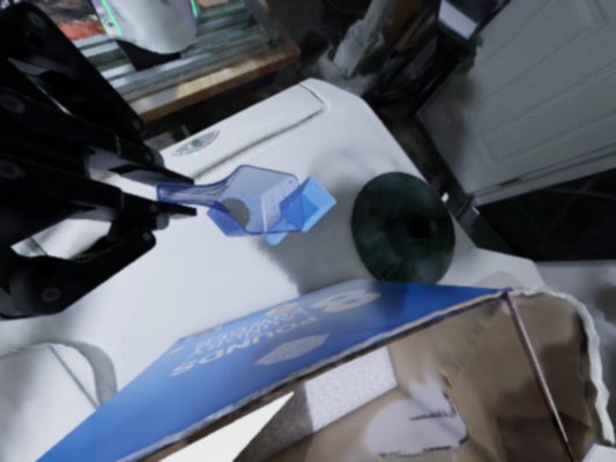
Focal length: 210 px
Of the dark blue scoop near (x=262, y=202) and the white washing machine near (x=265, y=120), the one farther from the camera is the white washing machine.
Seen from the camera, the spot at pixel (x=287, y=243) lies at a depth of 359mm.
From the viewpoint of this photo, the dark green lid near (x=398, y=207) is 413mm away.
